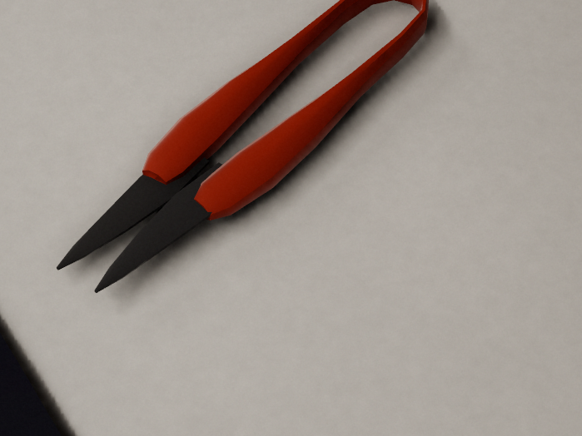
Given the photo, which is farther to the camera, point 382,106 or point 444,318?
point 382,106

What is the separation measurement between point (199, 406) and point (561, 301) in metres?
0.075

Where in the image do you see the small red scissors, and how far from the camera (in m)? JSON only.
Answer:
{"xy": [178, 166], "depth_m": 0.369}

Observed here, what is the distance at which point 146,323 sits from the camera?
352mm

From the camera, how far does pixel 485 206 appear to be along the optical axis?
1.209ft

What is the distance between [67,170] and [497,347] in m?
0.100

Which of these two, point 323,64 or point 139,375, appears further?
point 323,64

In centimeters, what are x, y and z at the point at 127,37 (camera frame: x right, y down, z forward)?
(-3.7, -4.1, 40.3)

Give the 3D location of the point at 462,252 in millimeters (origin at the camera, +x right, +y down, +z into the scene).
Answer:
(35, 7, 361)

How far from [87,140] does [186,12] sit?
4.4cm

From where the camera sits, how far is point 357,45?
400mm

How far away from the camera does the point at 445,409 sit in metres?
0.337

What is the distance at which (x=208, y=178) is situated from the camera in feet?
1.204

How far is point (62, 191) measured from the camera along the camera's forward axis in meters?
0.374

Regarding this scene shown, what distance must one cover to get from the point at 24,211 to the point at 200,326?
0.048 metres

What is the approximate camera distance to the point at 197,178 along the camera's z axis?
36.8 cm

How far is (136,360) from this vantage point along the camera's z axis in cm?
34.6

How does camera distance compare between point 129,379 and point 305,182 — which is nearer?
point 129,379
